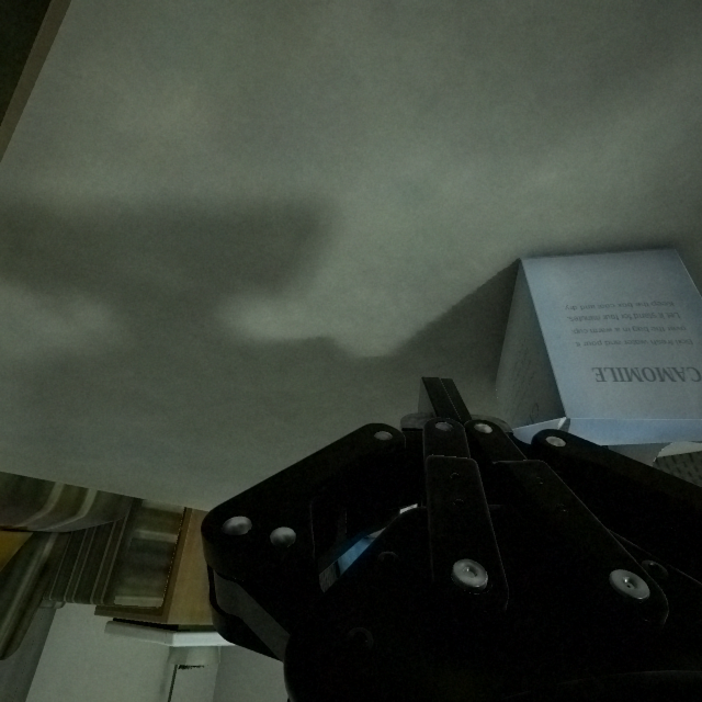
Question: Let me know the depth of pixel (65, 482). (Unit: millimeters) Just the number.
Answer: 652

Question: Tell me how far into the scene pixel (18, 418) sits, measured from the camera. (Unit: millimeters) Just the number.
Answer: 420

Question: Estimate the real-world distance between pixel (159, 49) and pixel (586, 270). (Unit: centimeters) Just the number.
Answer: 18.5

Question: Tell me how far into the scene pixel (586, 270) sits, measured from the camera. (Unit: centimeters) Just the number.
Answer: 19.2

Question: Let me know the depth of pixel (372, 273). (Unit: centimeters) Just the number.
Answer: 21.7

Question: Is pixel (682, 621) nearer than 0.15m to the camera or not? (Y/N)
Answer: Y

